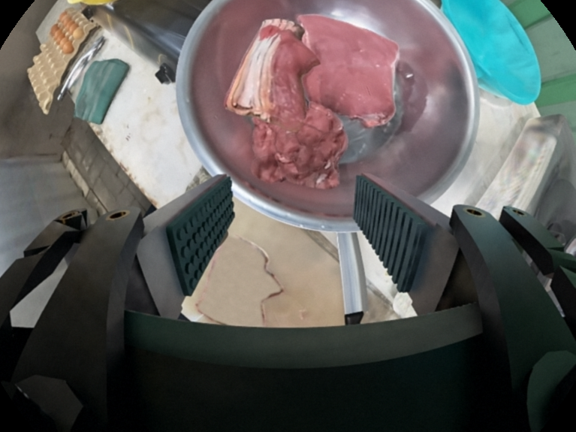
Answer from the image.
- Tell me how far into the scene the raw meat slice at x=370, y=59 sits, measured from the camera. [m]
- Approximately 0.190 metres.
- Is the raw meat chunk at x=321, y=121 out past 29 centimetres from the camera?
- No.
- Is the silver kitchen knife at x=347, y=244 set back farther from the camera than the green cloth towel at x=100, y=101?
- No.
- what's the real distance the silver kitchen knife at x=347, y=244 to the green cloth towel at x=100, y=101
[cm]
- It comes to 56.9 centimetres.
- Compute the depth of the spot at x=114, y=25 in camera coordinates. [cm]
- Approximately 25.8 centimetres.
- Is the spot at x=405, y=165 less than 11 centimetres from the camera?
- No.
